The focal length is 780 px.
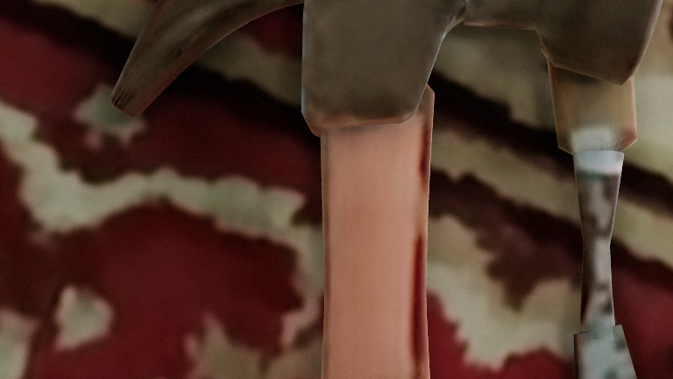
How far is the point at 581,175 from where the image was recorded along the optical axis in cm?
17.6

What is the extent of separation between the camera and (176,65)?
0.165 m

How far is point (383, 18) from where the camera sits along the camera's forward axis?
0.490 ft

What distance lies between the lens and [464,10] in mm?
159

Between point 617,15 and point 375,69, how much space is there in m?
0.045

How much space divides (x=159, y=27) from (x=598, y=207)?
4.05 inches

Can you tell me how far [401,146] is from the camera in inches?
6.12

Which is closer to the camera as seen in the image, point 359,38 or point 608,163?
point 359,38

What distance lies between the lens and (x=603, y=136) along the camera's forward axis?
6.76 inches

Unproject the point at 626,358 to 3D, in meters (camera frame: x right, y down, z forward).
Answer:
(0.064, 0.037, 0.173)

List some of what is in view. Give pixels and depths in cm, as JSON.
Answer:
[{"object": "wood handled chisel", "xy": [599, 136], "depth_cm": 17.2}]

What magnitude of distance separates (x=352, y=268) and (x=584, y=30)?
0.062m

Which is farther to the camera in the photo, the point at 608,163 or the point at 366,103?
the point at 608,163

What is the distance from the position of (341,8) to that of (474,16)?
0.092ft

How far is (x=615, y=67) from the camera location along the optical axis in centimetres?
15.1

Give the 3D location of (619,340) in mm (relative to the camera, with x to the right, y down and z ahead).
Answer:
(63, 33, 173)

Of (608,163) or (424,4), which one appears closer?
(424,4)

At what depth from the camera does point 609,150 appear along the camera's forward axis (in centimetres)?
17.5
